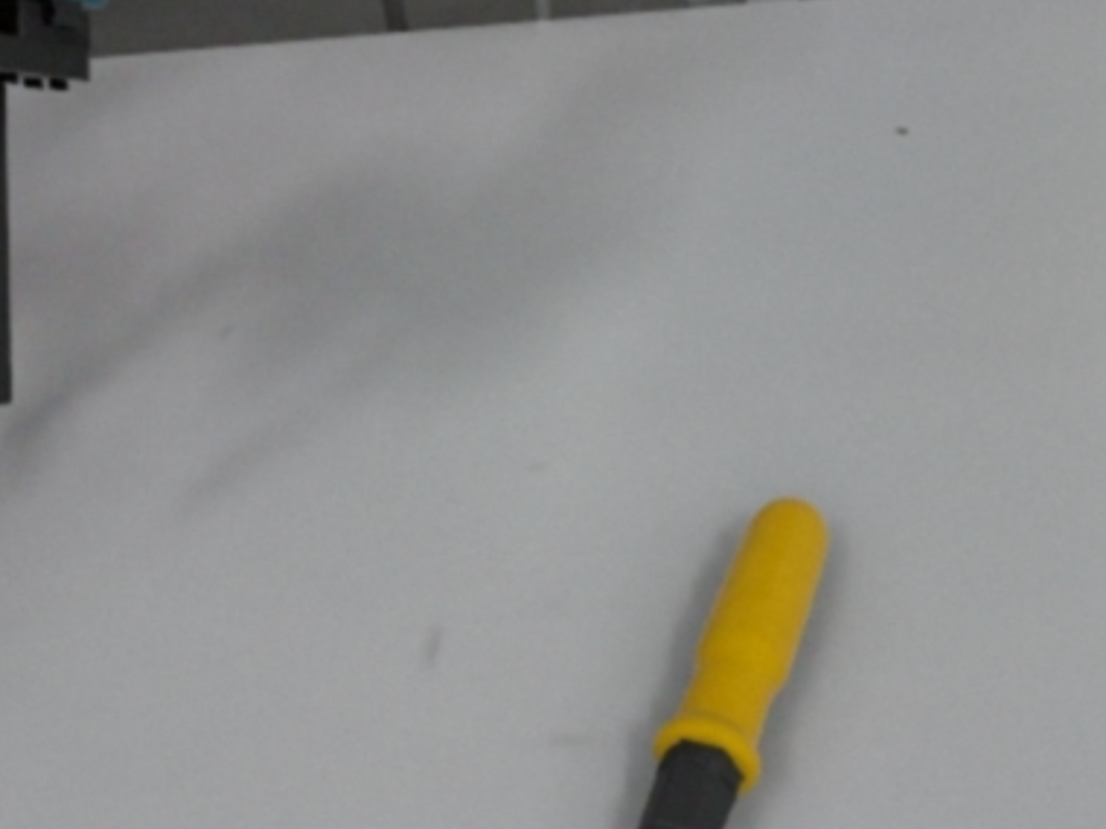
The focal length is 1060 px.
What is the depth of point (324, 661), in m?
0.239
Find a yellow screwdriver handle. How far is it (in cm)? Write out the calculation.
Location: (781, 562)
Opposite edges: (707, 621), (793, 658)
Apparent size = √((793 - 707)² + (658 - 621)²) = 94 px
Real size ≈ 1.8 cm
Depth = focal length · real size / apparent size = 1060 · 1.8 / 94 = 20.3 cm
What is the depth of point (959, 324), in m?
0.303
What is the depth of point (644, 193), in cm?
40.1
